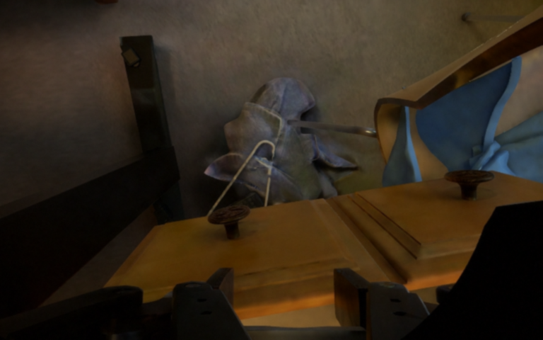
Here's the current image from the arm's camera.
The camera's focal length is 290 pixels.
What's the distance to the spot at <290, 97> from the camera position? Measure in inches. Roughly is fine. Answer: 31 inches.
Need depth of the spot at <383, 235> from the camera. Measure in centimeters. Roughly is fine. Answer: It's roughly 20 centimeters from the lens.
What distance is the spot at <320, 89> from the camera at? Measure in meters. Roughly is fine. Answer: Roughly 0.86 meters.
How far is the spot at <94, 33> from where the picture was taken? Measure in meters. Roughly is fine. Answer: The depth is 0.80 meters.
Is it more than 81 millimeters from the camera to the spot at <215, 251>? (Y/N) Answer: Y
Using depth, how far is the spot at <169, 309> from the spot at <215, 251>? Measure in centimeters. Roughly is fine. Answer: My estimate is 12 centimeters.
